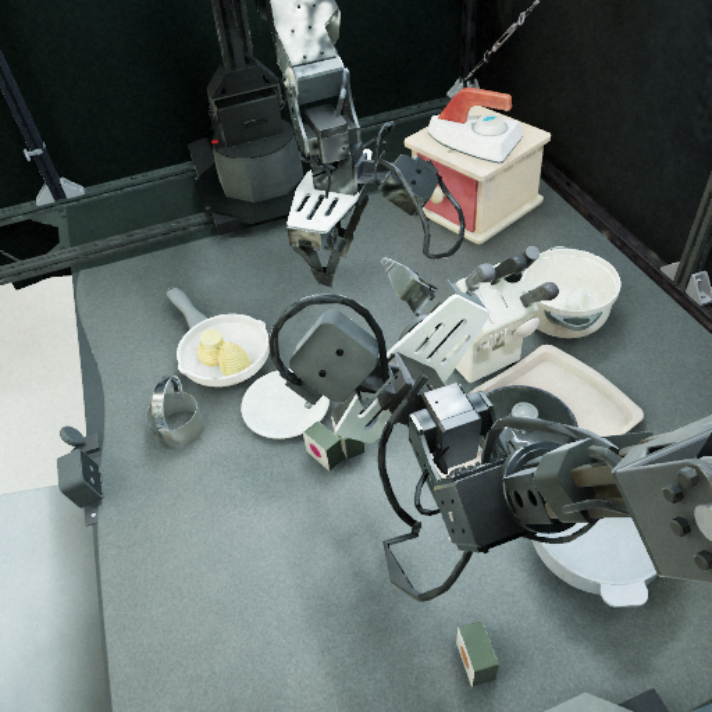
depth to the white frying pan at 234,328: 33.3 inches
the grey metal container at 192,434 depth value: 29.0 inches
the pale pink tray at 570,383 observed depth: 29.9 inches
the spot at 326,520 camera distance: 26.2 inches
the green block at 470,640 camera depth: 21.2 inches
Euclidean the pale pink tray at 570,383–the spot at 636,276: 8.7 inches
